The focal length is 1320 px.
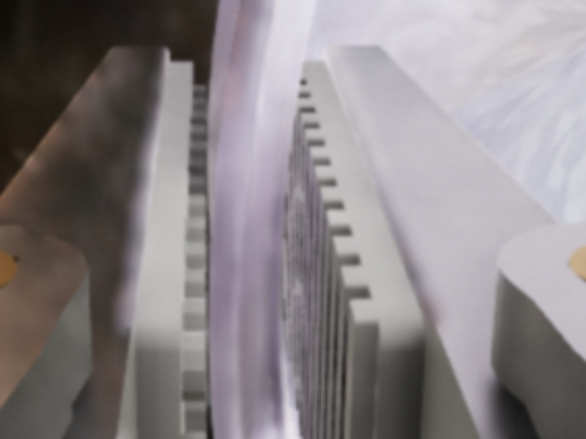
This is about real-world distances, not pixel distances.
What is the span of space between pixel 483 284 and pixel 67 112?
0.122 ft

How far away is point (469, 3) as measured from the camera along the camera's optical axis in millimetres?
154

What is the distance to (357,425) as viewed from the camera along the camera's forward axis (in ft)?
0.194

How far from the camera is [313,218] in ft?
0.262

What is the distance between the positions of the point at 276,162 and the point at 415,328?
2.9 centimetres

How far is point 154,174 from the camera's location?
0.077 meters

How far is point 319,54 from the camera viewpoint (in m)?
0.142

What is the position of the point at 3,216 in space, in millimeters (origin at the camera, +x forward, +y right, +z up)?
(67, -15, 0)

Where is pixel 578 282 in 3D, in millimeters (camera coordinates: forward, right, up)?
(47, 10, -2)

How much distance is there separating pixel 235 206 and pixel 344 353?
0.72 inches

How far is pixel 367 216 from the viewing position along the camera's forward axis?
71mm

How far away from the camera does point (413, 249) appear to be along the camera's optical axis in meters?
0.063

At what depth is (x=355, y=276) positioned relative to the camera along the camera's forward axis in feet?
0.205

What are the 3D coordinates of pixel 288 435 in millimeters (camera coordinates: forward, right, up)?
(96, 0, -16)

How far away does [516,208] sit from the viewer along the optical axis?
0.069m

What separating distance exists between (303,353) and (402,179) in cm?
2.0
